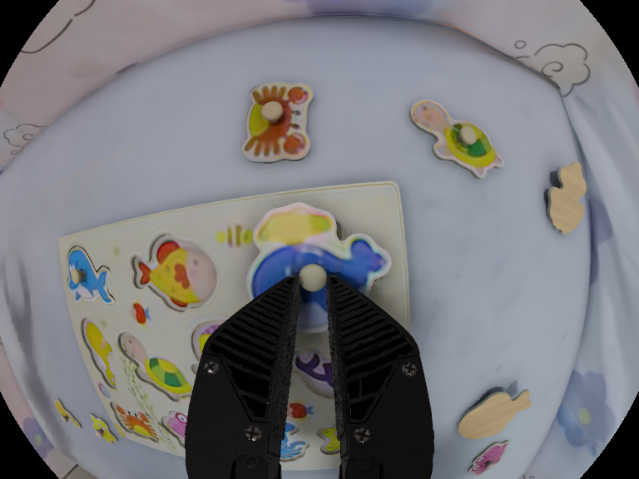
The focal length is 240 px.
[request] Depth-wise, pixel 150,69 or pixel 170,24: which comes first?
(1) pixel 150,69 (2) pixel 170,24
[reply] 2
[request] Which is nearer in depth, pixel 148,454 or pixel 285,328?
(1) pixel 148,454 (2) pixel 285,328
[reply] 2
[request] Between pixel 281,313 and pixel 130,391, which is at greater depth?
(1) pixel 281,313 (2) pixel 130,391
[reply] 2
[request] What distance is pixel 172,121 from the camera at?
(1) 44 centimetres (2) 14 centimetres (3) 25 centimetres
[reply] 2
